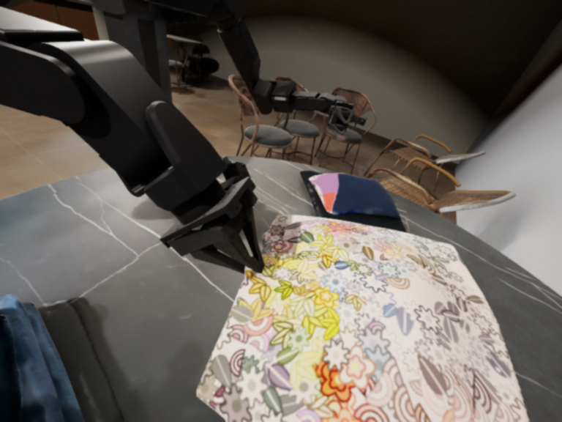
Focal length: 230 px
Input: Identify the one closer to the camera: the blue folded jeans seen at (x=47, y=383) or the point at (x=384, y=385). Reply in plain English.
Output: The point at (x=384, y=385) is nearer.
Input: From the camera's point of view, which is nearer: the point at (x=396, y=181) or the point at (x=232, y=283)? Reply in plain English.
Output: I'd say the point at (x=232, y=283).
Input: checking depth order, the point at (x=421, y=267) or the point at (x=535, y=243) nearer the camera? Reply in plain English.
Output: Going with the point at (x=421, y=267).
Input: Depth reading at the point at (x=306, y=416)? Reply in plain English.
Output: I'd say 17.5 cm.
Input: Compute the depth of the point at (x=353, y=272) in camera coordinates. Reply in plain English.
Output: It's roughly 26.1 cm from the lens.
